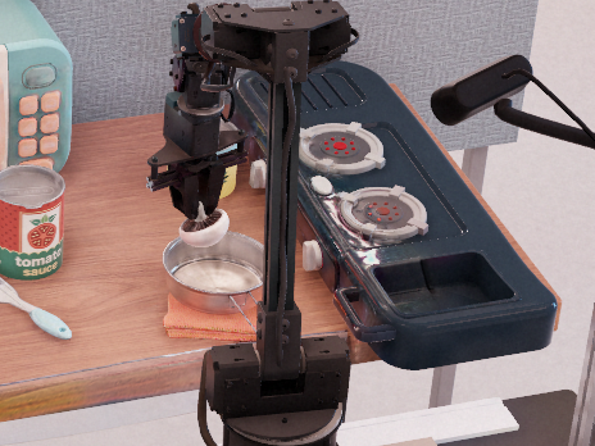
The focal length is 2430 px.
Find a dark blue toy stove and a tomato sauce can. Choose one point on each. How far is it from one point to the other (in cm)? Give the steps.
Dark blue toy stove: pixel (364, 183), depth ~ 224.0 cm
Tomato sauce can: pixel (12, 237), depth ~ 213.2 cm
Difference across the image ~ 32.1 cm
Depth difference = 224.0 - 213.2 = 10.8 cm
Distance = sqrt(difference across the image**2 + depth difference**2) = sqrt(32.1**2 + 10.8**2) = 33.9 cm
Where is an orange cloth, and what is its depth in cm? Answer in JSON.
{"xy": [235, 327], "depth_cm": 209.9}
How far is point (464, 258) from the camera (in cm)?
215.0
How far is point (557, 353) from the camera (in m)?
3.32
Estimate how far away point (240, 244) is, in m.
2.17
